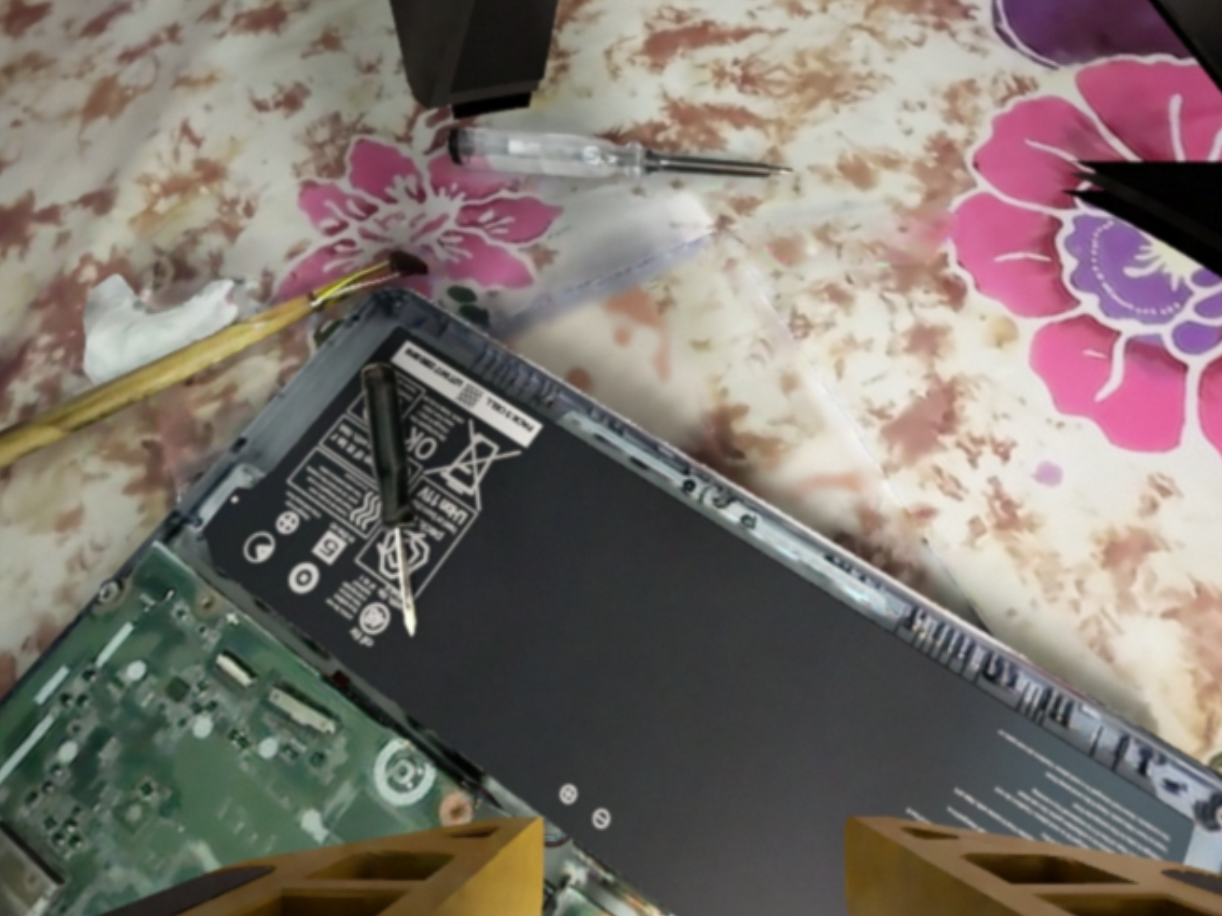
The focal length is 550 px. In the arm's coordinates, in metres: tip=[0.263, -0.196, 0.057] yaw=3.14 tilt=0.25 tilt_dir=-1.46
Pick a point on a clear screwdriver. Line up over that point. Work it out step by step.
Clear screwdriver: at (609, 155)
Where the gripper would land: (680, 747)
Error right in the image: about -0.024 m
Error up in the image: about 0.203 m
Image right, in the arm's axes = (cos(yaw), sin(yaw)) = (cos(3.14), sin(3.14)) = (-1.000, 0.002)
Image up, in the arm's axes = (-sin(yaw), cos(yaw)) = (-0.002, -1.000)
Move = error right * image right + error up * image up = -0.024 * (-1.000, 0.002) + 0.203 * (-0.002, -1.000) = (0.024, -0.203) m
Target = tip + move = (0.263, -0.196) + (0.024, -0.203) = (0.287, -0.399) m
Length of the move = sqrt(0.024^2 + (-0.203)^2) = 0.204 m
Lined up before the move (within 0.02 m)? 0.204 >= 0.02, so no
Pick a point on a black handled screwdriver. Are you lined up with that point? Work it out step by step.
Black handled screwdriver: at (381, 411)
Where the gripper would land: (680, 747)
Error right in the image: about -0.085 m
Error up in the image: about 0.089 m
Image right, in the arm's axes = (cos(yaw), sin(yaw)) = (cos(3.14), sin(3.14)) = (-1.000, 0.002)
Image up, in the arm's axes = (-sin(yaw), cos(yaw)) = (-0.002, -1.000)
Move = error right * image right + error up * image up = -0.085 * (-1.000, 0.002) + 0.089 * (-0.002, -1.000) = (0.085, -0.089) m
Target = tip + move = (0.263, -0.196) + (0.085, -0.089) = (0.348, -0.285) m
Length of the move = sqrt(0.085^2 + (-0.089)^2) = 0.123 m
Lined up (within 0.02 m)? 0.123 >= 0.02, so no
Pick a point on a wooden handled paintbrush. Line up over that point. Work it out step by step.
Wooden handled paintbrush: at (398, 262)
Where the gripper would land: (680, 747)
Error right in the image: about -0.105 m
Error up in the image: about 0.162 m
Image right, in the arm's axes = (cos(yaw), sin(yaw)) = (cos(3.14), sin(3.14)) = (-1.000, 0.002)
Image up, in the arm's axes = (-sin(yaw), cos(yaw)) = (-0.002, -1.000)
Move = error right * image right + error up * image up = -0.105 * (-1.000, 0.002) + 0.162 * (-0.002, -1.000) = (0.105, -0.162) m
Target = tip + move = (0.263, -0.196) + (0.105, -0.162) = (0.368, -0.358) m
Length of the move = sqrt(0.105^2 + (-0.162)^2) = 0.193 m
Lined up before the move (within 0.02 m)? 0.193 >= 0.02, so no
